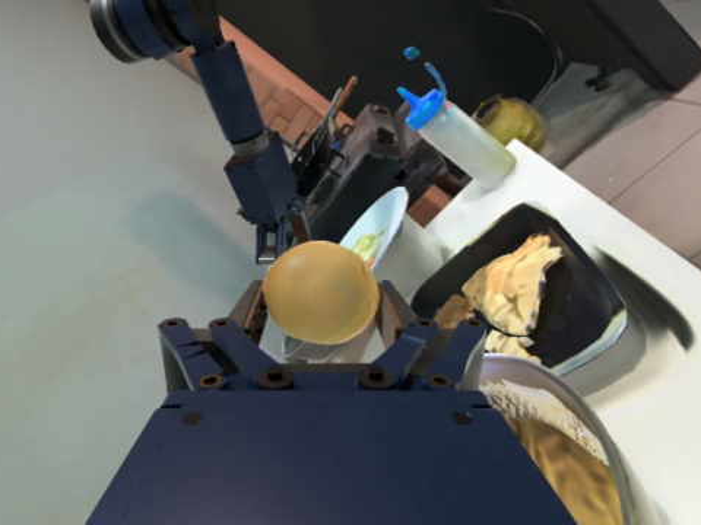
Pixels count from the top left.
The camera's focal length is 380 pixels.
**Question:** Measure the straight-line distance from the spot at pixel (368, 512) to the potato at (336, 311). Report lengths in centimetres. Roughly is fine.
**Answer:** About 11 cm apart.

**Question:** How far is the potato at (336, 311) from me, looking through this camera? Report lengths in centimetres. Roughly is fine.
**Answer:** That's 17 cm.

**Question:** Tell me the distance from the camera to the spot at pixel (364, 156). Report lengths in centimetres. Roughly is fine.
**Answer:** It's roughly 88 cm from the lens.

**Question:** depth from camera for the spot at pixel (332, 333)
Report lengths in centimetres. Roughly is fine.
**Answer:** Estimated at 18 cm.

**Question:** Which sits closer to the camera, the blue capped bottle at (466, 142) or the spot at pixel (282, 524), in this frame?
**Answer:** The spot at pixel (282, 524), it seems.

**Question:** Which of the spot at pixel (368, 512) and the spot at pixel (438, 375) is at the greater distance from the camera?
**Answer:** Farther: the spot at pixel (438, 375)

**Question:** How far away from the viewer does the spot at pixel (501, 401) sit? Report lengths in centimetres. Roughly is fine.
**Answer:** 31 cm.

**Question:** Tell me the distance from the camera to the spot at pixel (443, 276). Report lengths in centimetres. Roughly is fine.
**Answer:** Roughly 53 cm from the viewpoint.

